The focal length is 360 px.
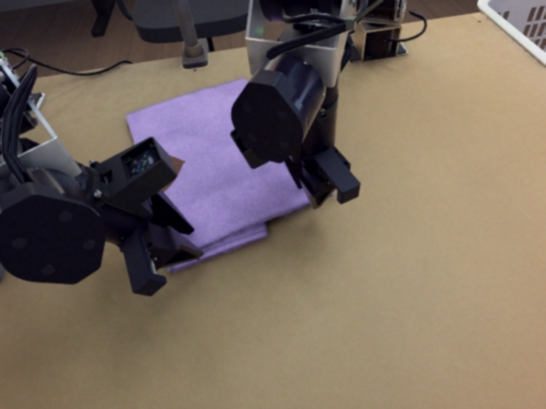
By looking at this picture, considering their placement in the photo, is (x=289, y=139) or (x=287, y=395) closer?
(x=289, y=139)

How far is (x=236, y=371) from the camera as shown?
1.150ft

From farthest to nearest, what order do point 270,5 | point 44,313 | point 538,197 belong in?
1. point 538,197
2. point 44,313
3. point 270,5

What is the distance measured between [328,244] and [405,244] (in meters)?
0.090

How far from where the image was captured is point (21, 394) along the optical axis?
0.354 metres

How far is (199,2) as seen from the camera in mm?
1356

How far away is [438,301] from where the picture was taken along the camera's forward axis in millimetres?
378

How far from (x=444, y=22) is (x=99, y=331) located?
826 millimetres

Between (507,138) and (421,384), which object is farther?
(507,138)

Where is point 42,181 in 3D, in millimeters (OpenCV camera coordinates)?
(-143, -14, 222)

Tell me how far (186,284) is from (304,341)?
0.150 metres

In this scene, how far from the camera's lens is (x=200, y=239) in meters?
0.435

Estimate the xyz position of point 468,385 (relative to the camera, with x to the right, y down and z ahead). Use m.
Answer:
(0.179, 0.166, 0.327)

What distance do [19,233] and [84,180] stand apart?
0.094 m

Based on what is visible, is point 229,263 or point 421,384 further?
point 229,263

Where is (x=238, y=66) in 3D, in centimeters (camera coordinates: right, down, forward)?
(-6.7, -26.9, 69.8)

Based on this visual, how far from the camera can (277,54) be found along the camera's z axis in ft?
0.775

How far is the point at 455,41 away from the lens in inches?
27.25

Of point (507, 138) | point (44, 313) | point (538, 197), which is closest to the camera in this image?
point (44, 313)

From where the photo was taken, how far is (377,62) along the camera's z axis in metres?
0.668

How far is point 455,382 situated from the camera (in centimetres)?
33.0

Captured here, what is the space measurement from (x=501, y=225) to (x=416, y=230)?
0.100m

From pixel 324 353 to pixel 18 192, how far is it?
0.957ft
